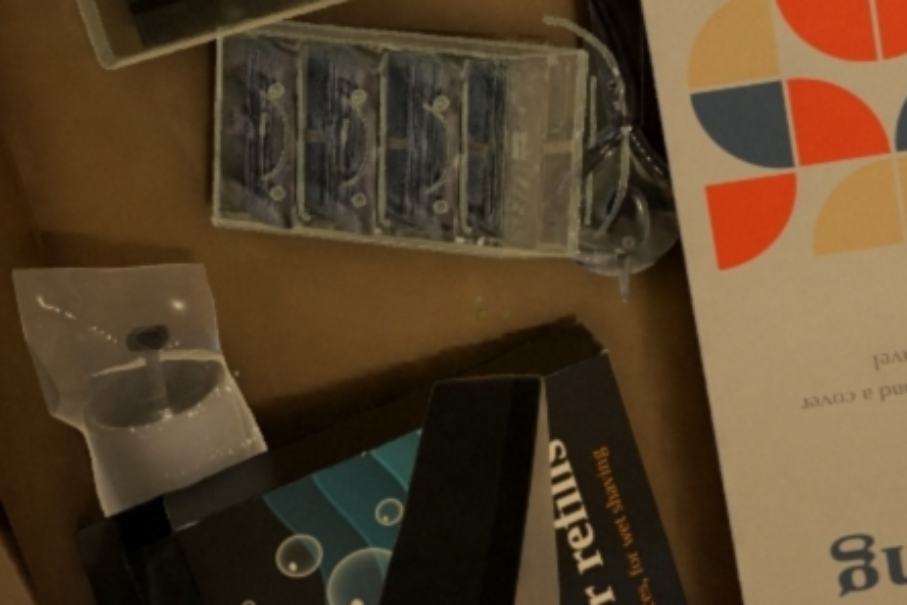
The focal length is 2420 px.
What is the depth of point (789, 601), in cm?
51.5
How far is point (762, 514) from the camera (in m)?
0.509
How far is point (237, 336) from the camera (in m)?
0.535
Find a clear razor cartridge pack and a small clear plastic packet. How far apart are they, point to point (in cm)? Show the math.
Clear razor cartridge pack: pixel (299, 95), depth ≈ 50.2 cm
Small clear plastic packet: pixel (92, 342), depth ≈ 50.0 cm
Difference in the image plane ≈ 6.6 cm
Depth difference = 50.2 - 50.0 = 0.2 cm
Total distance = √(difference in the image plane² + depth difference²) = √(6.6² + 0.2²) = 6.6 cm
